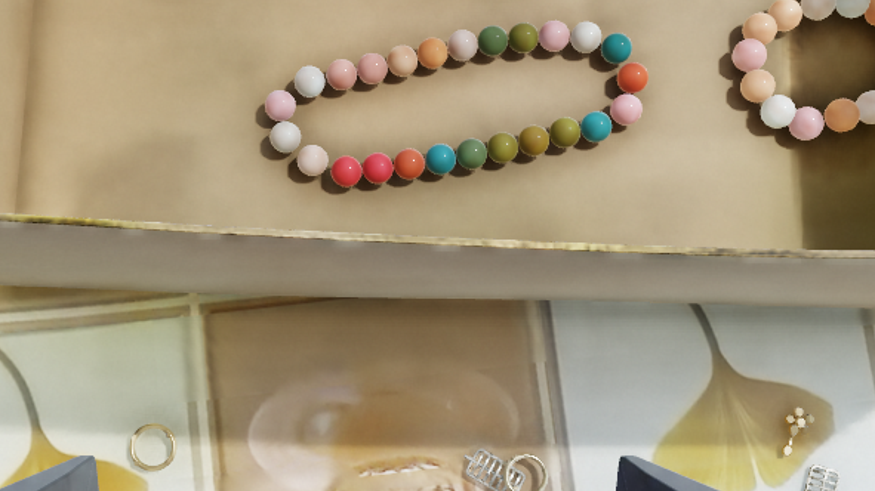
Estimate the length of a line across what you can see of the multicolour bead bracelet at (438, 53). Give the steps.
Physical span: about 8.3 cm
Edges: (327, 71), (599, 29)
Span in the image = sqrt((599 - 327)^2 + (71 - 29)^2) = 275 px
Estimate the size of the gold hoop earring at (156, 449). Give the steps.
Physical span: about 1.4 cm
Edges: (131, 436), (174, 458)
Span in the image = sqrt((174 - 131)^2 + (458 - 436)^2) = 48 px
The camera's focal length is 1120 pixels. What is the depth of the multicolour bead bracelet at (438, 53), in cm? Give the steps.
Distance from the camera = focal length * physical span / span in the image = 1120 * 8.3 / 275 = 33.8 cm
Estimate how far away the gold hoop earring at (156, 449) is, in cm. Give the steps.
Distance from the camera = focal length * physical span / span in the image = 1120 * 1.4 / 48 = 32.7 cm
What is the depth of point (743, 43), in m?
0.336
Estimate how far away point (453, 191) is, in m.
0.339
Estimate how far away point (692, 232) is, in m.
0.336
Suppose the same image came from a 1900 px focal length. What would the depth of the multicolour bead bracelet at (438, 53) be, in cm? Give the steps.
Distance from the camera = focal length * physical span / span in the image = 1900 * 8.3 / 275 = 57.3 cm
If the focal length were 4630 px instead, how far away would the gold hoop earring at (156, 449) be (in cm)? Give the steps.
Distance from the camera = focal length * physical span / span in the image = 4630 * 1.4 / 48 = 135.0 cm
